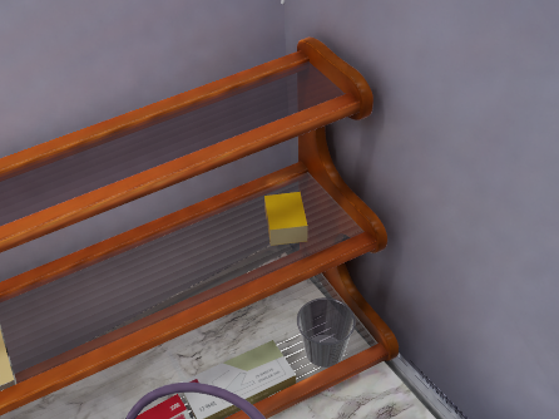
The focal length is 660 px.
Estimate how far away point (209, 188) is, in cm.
75.1
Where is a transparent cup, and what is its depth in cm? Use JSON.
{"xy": [315, 316], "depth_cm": 71.1}
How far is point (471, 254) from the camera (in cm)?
56.5
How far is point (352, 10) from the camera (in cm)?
55.1
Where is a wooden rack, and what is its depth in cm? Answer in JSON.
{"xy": [69, 345], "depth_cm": 59.0}
